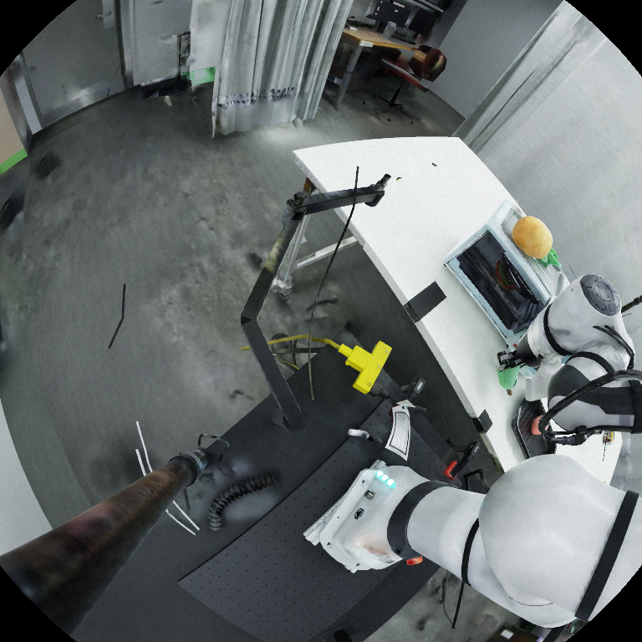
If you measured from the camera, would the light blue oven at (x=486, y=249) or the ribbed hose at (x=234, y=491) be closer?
The ribbed hose is the nearer one.
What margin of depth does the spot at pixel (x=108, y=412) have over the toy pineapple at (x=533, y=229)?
Approximately 534 mm.
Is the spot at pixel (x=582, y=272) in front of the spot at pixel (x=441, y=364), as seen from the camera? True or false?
false
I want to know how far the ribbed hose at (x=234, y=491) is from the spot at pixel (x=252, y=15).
They're about 1981 mm apart.
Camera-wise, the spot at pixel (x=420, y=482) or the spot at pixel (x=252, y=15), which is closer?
The spot at pixel (x=420, y=482) is closer.
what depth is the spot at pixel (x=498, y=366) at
It's roughly 480 mm from the lens.
